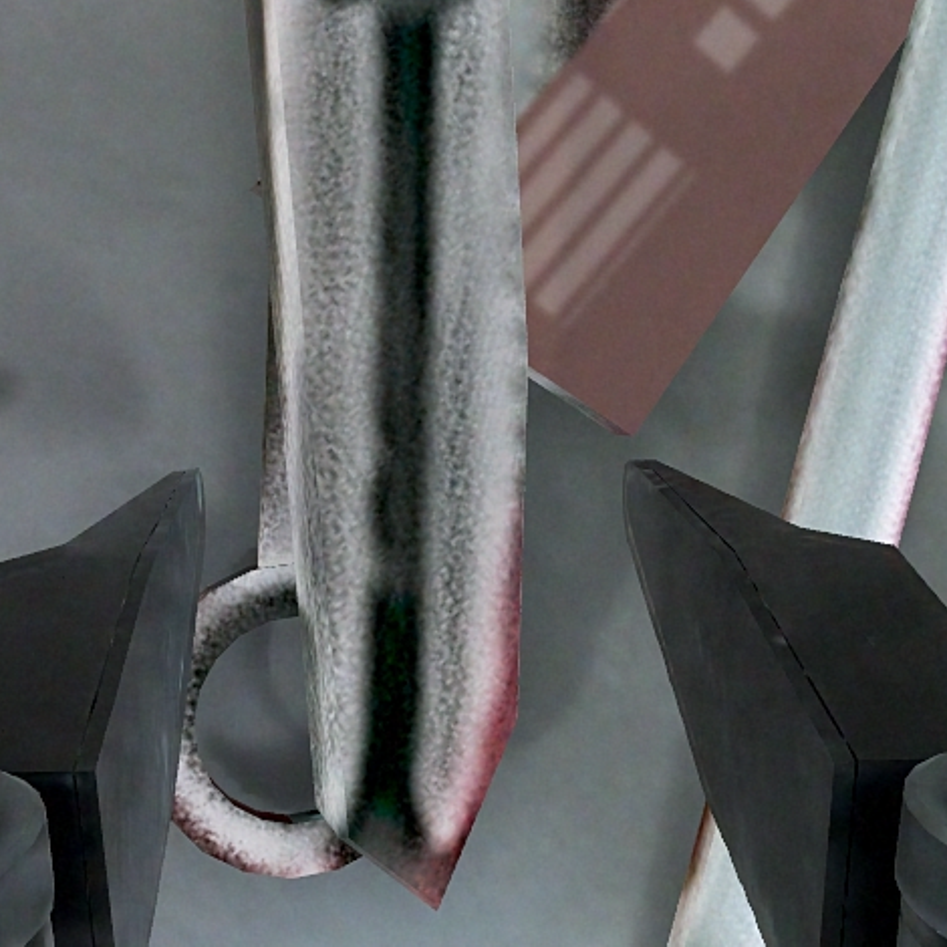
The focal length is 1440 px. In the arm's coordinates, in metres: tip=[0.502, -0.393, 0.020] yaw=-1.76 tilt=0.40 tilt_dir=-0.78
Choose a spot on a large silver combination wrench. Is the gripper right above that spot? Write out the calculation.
Large silver combination wrench: pixel (859, 420)
Going straight down, the gripper lands at: (383, 483)
Gap right in the image: about 0.055 m
Gap up in the image: about 0.004 m
Image right, in the arm's axes = (cos(yaw), sin(yaw)) = (cos(-1.76), sin(-1.76)) = (-0.188, -0.982)
Image up, in the arm's axes = (-sin(yaw), cos(yaw)) = (0.982, -0.188)
Move = gap right * image right + gap up * image up = 0.055 * (-0.188, -0.982) + 0.004 * (0.982, -0.188) = (-0.006, -0.055) m
Target = tip + move = (0.502, -0.393) + (-0.006, -0.055) = (0.496, -0.448) m
Distance to move = sqrt((-0.006)^2 + (-0.055)^2) = 0.055 m
Lined up (within 0.02 m)? 0.055 >= 0.02, so no
